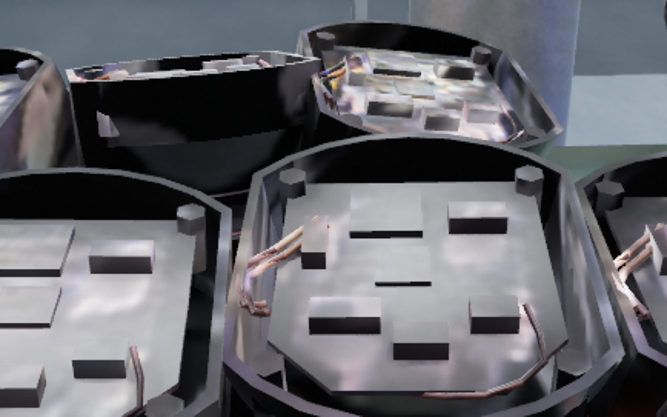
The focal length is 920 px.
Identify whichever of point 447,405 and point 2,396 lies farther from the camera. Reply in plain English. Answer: Of the two, point 447,405 and point 2,396, the farther is point 447,405.
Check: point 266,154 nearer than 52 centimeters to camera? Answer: yes
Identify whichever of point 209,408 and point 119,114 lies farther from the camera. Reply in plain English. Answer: From the camera's viewpoint, the farther of point 209,408 and point 119,114 is point 119,114.
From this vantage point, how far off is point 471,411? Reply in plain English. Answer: The estimated depth of point 471,411 from the camera is 17.3 centimeters.
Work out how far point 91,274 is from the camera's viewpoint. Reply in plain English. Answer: Point 91,274 appears at a camera distance of 16.6 centimeters.
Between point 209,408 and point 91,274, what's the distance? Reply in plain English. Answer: Point 209,408 and point 91,274 sit about 4.4 centimeters from each other.
